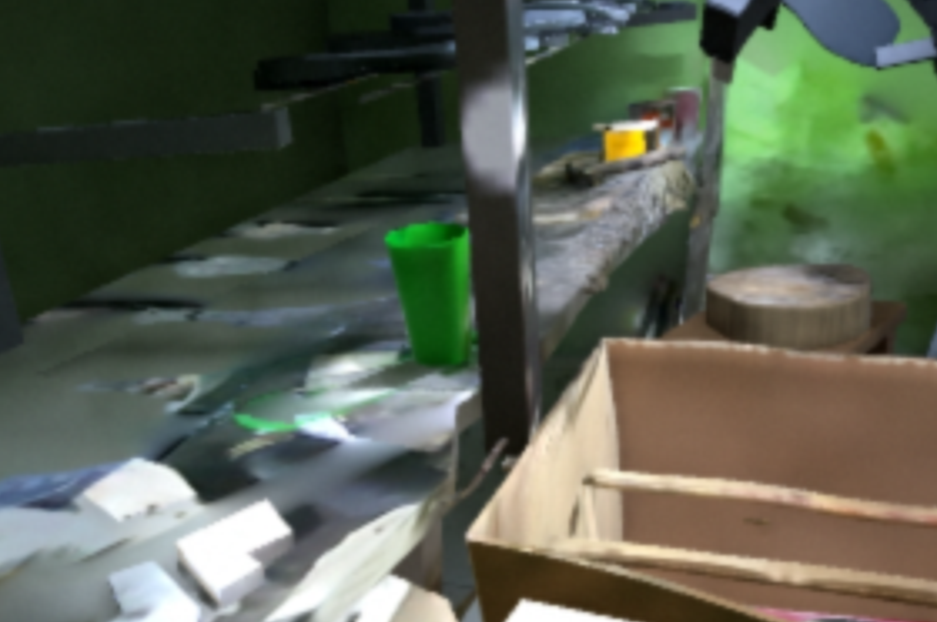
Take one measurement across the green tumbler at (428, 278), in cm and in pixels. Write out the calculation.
Actual size ≈ 12.7 cm
Edges: (426, 224), (433, 367)
Apparent size = √((433 − 426)² + (367 − 224)²) = 143 px
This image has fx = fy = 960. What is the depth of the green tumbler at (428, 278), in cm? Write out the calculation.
Distance from the camera = focal length × actual size / apparent size = 960 × 12.7 / 143 = 85.3 cm
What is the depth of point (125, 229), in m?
1.519
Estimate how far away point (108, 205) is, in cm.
147.9
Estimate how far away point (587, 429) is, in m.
0.846
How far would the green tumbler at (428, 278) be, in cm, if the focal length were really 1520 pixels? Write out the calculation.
Distance from the camera = focal length × actual size / apparent size = 1520 × 12.7 / 143 = 135.0 cm
